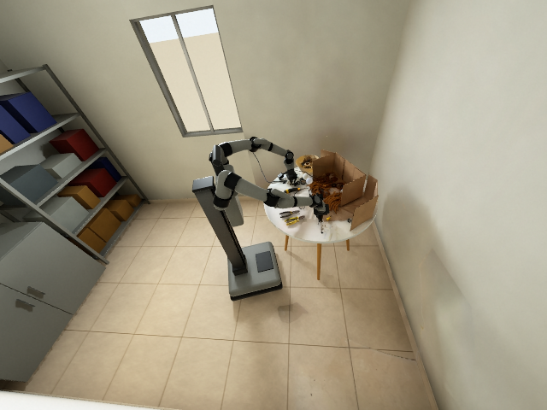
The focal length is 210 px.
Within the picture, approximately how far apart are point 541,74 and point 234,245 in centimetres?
171.1

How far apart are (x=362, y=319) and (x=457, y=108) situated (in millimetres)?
1599

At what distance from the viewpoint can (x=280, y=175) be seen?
1.638m

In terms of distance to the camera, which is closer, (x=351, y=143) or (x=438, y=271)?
(x=438, y=271)

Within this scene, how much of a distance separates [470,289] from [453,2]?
1.416 metres

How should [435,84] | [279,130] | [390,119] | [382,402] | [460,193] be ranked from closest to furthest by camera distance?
[460,193]
[435,84]
[382,402]
[390,119]
[279,130]

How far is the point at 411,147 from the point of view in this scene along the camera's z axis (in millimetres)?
1497

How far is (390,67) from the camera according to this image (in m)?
1.741

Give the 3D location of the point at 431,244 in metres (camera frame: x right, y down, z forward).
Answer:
(0.978, 0.246, 1.300)

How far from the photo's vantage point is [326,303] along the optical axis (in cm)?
185.8

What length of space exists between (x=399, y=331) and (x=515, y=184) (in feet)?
4.551

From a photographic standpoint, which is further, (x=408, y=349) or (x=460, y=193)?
(x=408, y=349)

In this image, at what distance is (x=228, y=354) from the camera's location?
168.1 centimetres

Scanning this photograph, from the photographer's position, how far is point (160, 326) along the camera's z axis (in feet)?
6.217

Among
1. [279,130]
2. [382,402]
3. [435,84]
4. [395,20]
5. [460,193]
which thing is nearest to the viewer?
[460,193]

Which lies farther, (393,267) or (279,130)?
(279,130)

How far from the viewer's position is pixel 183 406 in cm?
149.2

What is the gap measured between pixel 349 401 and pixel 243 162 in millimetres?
2316

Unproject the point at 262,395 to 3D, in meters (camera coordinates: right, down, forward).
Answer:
(-0.075, 1.347, 1.479)

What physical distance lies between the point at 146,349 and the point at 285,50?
275.1 centimetres

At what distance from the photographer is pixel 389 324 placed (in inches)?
66.54

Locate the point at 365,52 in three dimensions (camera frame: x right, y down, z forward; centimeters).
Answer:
(73.7, -122.3, 168.2)

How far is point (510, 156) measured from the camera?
0.787 m
